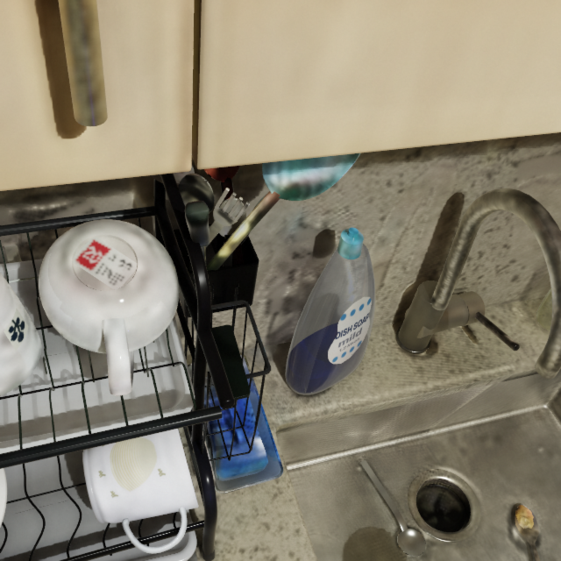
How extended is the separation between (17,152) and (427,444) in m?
0.918

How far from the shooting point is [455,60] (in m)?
0.303

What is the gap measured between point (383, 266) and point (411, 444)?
32.7 cm

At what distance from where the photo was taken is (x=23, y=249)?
0.698 meters

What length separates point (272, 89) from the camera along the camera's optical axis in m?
0.285

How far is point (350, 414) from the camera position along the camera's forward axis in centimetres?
91.8

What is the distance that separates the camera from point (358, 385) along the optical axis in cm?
93.7

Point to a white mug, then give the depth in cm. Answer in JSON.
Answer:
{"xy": [110, 273], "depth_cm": 50.2}

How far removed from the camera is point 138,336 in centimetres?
51.0

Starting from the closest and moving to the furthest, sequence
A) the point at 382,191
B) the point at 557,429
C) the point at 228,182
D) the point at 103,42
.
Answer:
the point at 103,42 < the point at 228,182 < the point at 382,191 < the point at 557,429

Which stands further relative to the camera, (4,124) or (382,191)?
(382,191)

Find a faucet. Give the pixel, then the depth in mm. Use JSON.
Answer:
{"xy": [493, 197], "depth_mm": 737}

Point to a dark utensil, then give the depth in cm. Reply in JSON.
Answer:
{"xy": [200, 225], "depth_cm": 45.6}

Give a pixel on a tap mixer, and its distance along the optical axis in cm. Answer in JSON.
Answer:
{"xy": [474, 304], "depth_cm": 97.0}

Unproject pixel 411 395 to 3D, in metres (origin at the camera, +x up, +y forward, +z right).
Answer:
(-0.165, 0.936, 0.188)

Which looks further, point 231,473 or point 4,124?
point 231,473

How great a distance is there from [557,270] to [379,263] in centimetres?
28.2

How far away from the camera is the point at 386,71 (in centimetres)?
29.6

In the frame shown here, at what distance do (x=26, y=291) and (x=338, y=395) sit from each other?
1.495 feet

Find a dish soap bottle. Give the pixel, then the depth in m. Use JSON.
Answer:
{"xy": [330, 319], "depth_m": 0.799}

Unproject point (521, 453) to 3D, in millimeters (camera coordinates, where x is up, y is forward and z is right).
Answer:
(-283, 1066, 393)

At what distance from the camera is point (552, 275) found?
662mm
